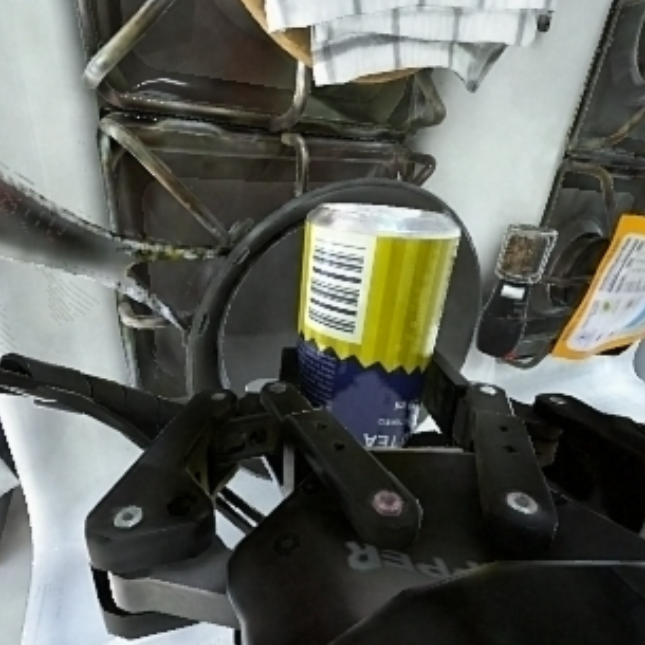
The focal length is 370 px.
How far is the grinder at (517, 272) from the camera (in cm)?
33.7
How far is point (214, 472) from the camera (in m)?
0.116
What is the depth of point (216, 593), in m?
0.066
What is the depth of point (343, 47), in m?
0.178
